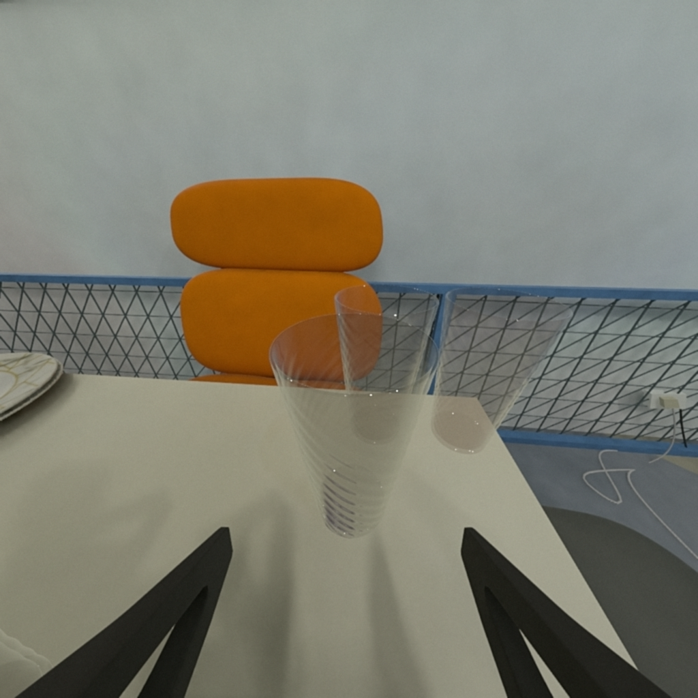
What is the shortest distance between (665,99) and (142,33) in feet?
4.659

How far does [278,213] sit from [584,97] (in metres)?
0.880

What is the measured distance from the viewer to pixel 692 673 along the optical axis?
0.254m

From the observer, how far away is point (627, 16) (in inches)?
21.05

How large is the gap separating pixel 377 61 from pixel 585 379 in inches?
55.40

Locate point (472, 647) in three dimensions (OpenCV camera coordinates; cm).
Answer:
(6.8, 16.4, 12.4)

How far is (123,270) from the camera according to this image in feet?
3.185

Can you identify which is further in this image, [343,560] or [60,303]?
[60,303]

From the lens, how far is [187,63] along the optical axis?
643 millimetres

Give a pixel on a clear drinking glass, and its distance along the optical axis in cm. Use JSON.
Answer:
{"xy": [369, 362], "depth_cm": 16.4}

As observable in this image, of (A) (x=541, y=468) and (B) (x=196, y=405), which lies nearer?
(B) (x=196, y=405)

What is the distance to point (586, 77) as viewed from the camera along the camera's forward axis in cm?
58.6

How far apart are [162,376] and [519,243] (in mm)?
1780

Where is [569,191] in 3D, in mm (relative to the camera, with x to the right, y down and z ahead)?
(687, -491, 701)

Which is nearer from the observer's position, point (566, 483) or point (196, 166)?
point (196, 166)

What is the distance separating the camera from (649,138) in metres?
0.629

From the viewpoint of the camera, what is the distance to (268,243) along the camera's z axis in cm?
65.8

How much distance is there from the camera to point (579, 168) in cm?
67.2
